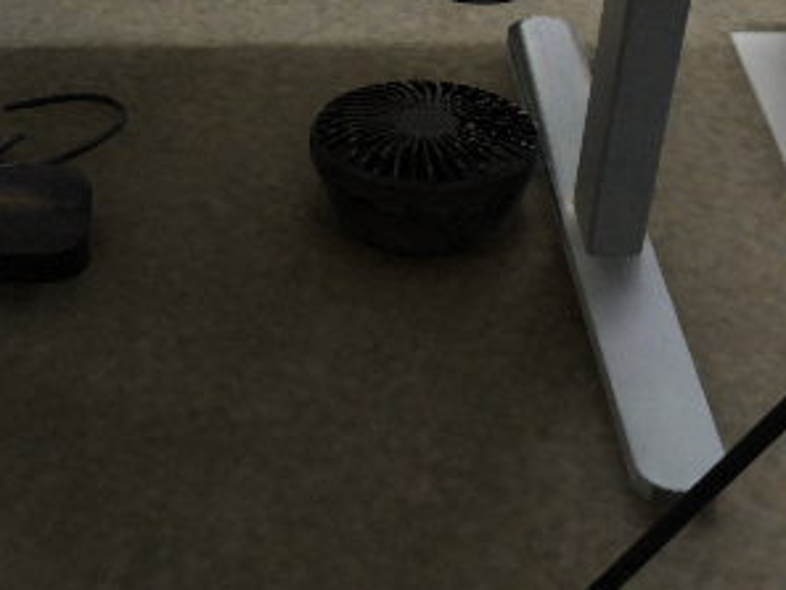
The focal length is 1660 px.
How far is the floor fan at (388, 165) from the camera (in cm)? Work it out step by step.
Actual span: about 19.5 cm
Edges: (309, 158), (531, 178)
Span in pixels = sqrt((531 - 309)^2 + (178 - 158)^2) = 223 px
Distance = focal length * actual span / span in pixels = 1660 * 19.5 / 223 = 145.2 cm
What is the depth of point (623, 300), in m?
1.389
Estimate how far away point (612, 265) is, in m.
1.422
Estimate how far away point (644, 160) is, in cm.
136.1
